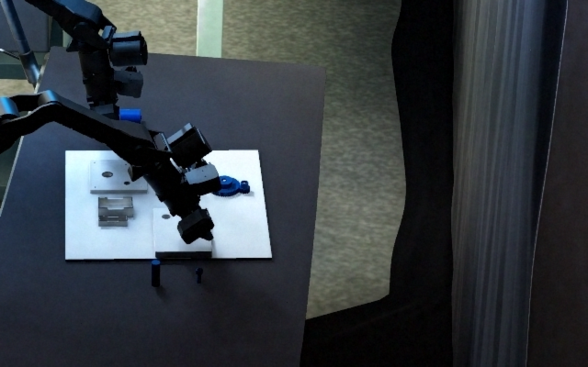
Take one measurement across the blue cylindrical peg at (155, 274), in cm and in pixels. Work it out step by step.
Real size ~ 5.3 cm
Edge pixels: (155, 259), (155, 287)
Size in pixels = 287 - 259 = 28 px
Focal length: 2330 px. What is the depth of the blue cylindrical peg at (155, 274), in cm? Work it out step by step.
Depth = focal length * real size / size in pixels = 2330 * 5.3 / 28 = 441.0 cm
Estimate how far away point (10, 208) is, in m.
4.448
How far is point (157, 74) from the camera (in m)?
4.911
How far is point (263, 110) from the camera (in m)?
4.805
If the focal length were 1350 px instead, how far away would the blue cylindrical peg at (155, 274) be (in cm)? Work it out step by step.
Depth = focal length * real size / size in pixels = 1350 * 5.3 / 28 = 255.5 cm
